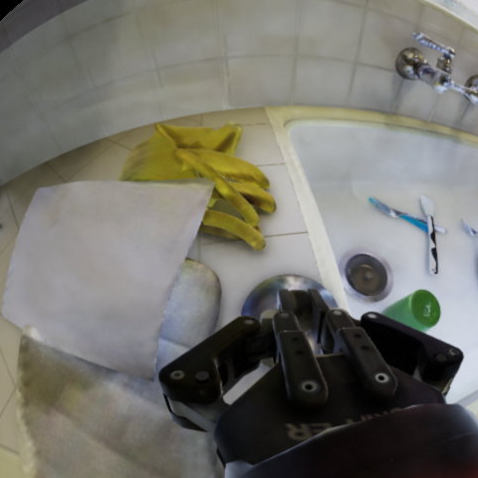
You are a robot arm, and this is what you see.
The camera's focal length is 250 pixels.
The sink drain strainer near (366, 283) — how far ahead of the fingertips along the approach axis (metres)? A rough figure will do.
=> About 0.25 metres, forward only.
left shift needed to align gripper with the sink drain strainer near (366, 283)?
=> No.
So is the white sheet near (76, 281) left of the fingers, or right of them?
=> That's left.
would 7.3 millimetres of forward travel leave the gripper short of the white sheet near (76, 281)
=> Yes.
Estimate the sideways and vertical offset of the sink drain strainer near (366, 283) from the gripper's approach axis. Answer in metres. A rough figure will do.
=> Shift 0.18 metres to the right and 0.08 metres down.
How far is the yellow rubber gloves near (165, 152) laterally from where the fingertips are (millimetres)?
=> I'd say 129 millimetres to the left.
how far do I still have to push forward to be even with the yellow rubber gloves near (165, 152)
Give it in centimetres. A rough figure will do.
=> I'd say 12 centimetres.
